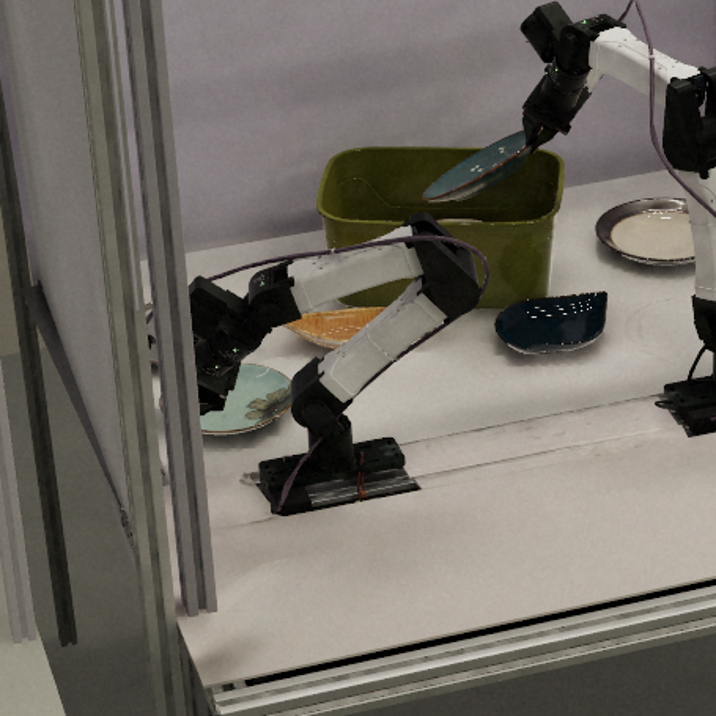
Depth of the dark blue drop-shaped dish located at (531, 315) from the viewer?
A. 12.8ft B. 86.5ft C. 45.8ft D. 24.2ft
A.
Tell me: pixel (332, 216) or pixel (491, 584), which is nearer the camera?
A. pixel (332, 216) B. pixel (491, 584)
B.
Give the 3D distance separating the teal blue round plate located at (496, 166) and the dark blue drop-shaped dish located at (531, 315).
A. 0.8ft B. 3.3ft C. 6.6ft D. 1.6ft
A.
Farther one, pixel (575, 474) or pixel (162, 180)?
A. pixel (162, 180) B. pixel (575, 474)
B.
